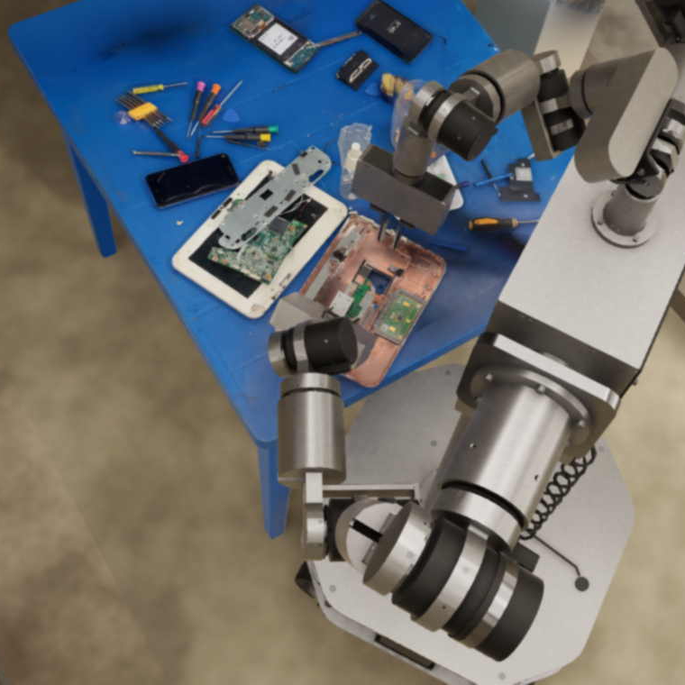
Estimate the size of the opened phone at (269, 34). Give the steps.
Real size ≈ 16.4 cm
Edges: (241, 15), (309, 62)
Apparent size = sqrt((309 - 241)^2 + (62 - 15)^2) = 83 px
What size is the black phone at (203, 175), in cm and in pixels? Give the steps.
Real size ≈ 15.2 cm
Edges: (149, 192), (234, 167)
Apparent size = sqrt((234 - 149)^2 + (192 - 167)^2) = 89 px
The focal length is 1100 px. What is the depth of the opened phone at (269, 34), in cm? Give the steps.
Distance from the camera = focal length * real size / apparent size = 1100 * 16.4 / 83 = 217.3 cm
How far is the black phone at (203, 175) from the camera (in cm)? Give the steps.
Distance from the camera = focal length * real size / apparent size = 1100 * 15.2 / 89 = 187.9 cm
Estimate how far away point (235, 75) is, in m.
2.031
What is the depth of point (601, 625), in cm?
247.2
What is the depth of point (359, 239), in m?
1.906
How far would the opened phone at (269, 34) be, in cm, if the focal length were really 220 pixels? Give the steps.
Distance from the camera = focal length * real size / apparent size = 220 * 16.4 / 83 = 43.5 cm
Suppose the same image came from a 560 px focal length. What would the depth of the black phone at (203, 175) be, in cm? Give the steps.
Distance from the camera = focal length * real size / apparent size = 560 * 15.2 / 89 = 95.6 cm
